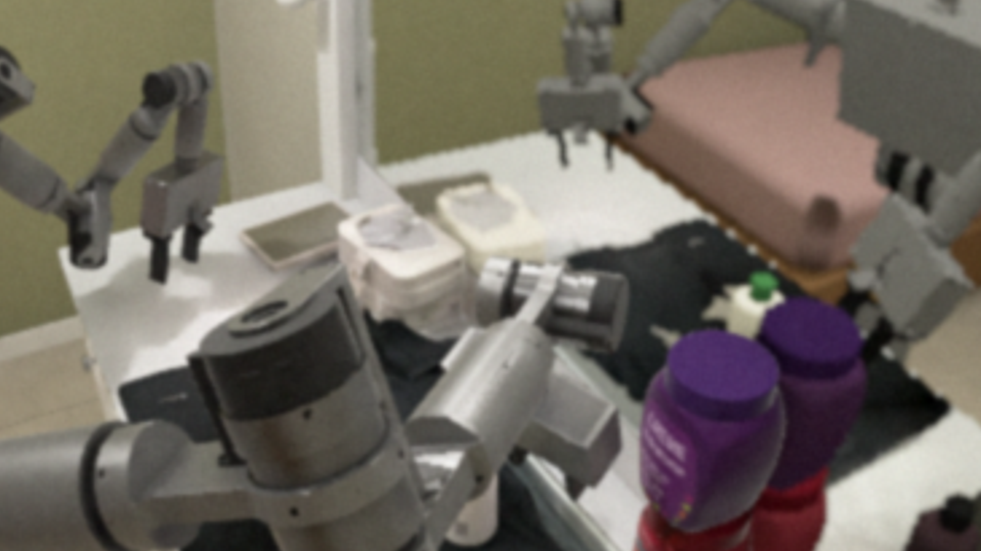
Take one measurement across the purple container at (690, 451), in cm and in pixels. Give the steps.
True size ~ 12.9 cm
Opposite edges: (639, 441), (773, 469)
Size in pixels = sqrt((773 - 639)**2 + (469 - 441)**2) = 137 px
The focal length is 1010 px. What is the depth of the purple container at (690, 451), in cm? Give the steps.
Distance = focal length * true size / size in pixels = 1010 * 12.9 / 137 = 95.1 cm
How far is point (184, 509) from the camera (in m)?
0.407
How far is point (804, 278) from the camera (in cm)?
84.0
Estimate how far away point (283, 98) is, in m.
2.082
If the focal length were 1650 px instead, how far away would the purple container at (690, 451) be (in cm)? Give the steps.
Distance = focal length * true size / size in pixels = 1650 * 12.9 / 137 = 155.4 cm
